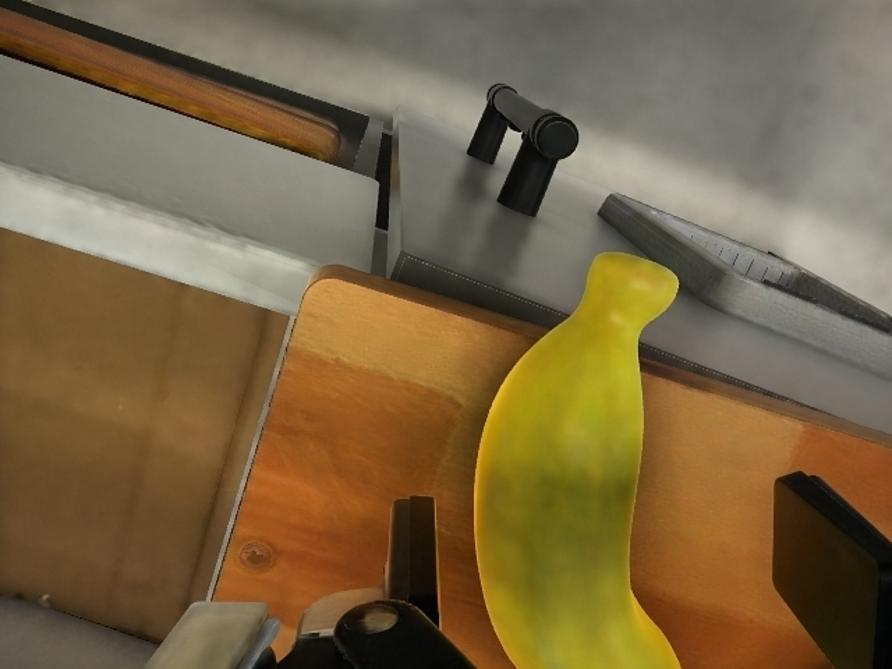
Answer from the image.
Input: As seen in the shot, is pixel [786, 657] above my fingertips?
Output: No
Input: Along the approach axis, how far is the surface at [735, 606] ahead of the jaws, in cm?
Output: About 2.9 cm
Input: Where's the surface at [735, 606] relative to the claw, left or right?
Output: Right
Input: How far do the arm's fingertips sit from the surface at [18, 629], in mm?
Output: About 218 mm
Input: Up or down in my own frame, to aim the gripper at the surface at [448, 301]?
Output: Up
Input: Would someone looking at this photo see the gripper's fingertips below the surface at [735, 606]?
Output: No
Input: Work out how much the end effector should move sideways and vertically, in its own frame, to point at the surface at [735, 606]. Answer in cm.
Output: Right 3.7 cm, then down 3.4 cm
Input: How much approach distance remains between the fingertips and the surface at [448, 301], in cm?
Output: About 3.3 cm
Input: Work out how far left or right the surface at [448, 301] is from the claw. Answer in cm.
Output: Left 2.6 cm
